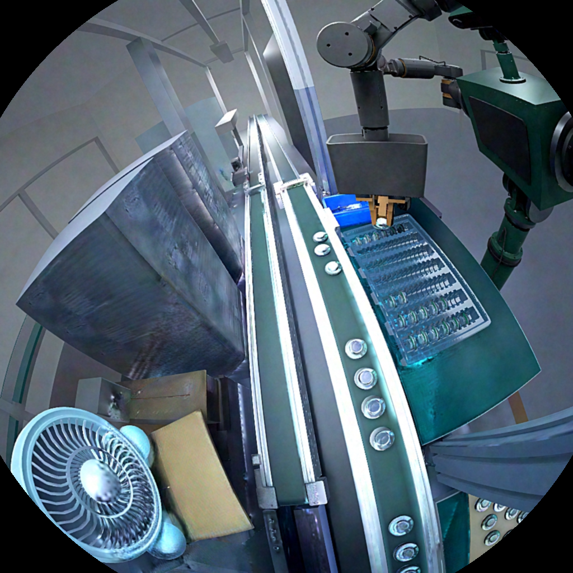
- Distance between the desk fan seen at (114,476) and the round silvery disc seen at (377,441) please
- 351 mm
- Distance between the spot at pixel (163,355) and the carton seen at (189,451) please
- 216 mm
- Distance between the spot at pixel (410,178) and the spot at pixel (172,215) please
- 386 mm
